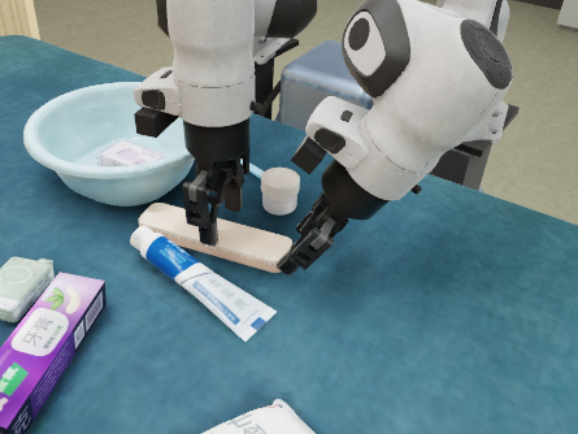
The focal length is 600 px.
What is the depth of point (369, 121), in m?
0.60
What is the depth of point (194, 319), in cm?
68.1
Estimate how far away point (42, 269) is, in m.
0.70
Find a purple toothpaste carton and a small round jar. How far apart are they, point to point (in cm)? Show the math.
Purple toothpaste carton: pixel (5, 403), depth ≈ 53.7 cm
Small round jar: pixel (287, 204), depth ≈ 83.5 cm
Difference across the image ≈ 30.4 cm
Depth difference = 83.5 − 53.7 = 29.8 cm
Distance = √(difference across the image² + depth difference²) = √(30.4² + 29.8²) = 42.6 cm
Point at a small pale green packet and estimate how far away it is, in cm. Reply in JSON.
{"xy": [24, 281], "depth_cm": 68.1}
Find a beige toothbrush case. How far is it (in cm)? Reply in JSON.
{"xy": [225, 255], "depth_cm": 75.8}
